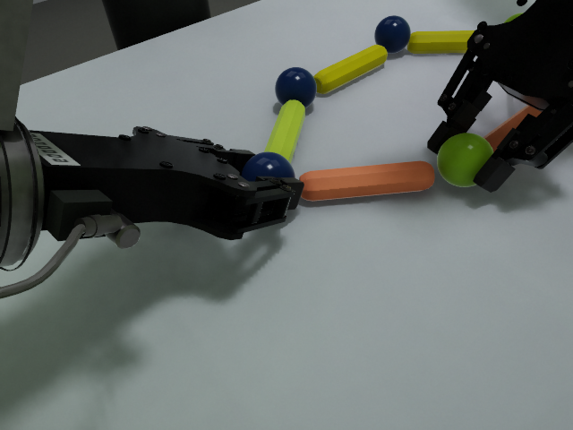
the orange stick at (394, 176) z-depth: 28.1 cm
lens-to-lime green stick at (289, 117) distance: 33.2 cm
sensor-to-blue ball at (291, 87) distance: 35.0 cm
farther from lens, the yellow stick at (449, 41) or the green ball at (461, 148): the yellow stick
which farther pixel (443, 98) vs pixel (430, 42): pixel (430, 42)
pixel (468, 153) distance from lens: 27.0 cm
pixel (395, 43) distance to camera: 42.2 cm
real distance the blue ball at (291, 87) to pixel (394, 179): 12.1 cm
